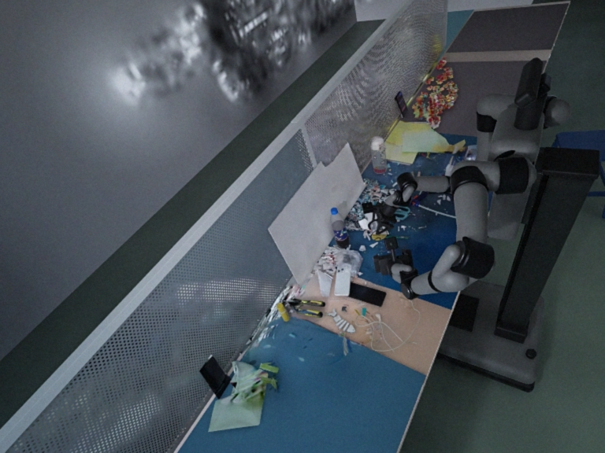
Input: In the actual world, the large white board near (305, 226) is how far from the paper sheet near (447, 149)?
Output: 0.94 m
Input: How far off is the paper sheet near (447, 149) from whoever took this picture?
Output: 1.79 m
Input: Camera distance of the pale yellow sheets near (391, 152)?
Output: 1.90 m
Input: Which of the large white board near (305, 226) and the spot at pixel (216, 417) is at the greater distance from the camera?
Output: The large white board near (305, 226)
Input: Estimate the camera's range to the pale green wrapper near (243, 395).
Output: 1.18 m
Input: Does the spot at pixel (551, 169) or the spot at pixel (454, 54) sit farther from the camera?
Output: The spot at pixel (454, 54)
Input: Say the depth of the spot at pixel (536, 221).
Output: 1.07 m
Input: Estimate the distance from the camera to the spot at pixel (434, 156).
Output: 1.79 m
